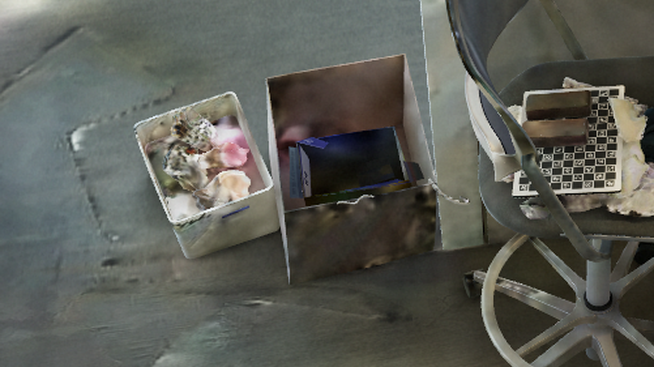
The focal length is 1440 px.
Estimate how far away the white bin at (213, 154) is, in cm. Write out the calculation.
True size ≈ 39.2 cm
Edges: (184, 106), (235, 244)
Size in the image = sqrt((235 - 184)^2 + (244 - 106)^2) = 147 px
Distance from the camera = focal length * true size / size in the image = 1440 * 39.2 / 147 = 384.0 cm
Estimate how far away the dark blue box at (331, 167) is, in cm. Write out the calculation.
True size ≈ 28.7 cm
Edges: (289, 175), (403, 156)
Size in the image = sqrt((403 - 289)^2 + (175 - 156)^2) = 116 px
Distance from the camera = focal length * true size / size in the image = 1440 * 28.7 / 116 = 356.3 cm
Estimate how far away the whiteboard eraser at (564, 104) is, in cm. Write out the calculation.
True size ≈ 13.2 cm
Edges: (524, 108), (592, 102)
Size in the image = sqrt((592 - 524)^2 + (108 - 102)^2) = 68 px
Distance from the camera = focal length * true size / size in the image = 1440 * 13.2 / 68 = 279.5 cm
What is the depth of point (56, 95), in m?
4.028
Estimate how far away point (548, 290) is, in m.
3.476
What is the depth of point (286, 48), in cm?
413.9
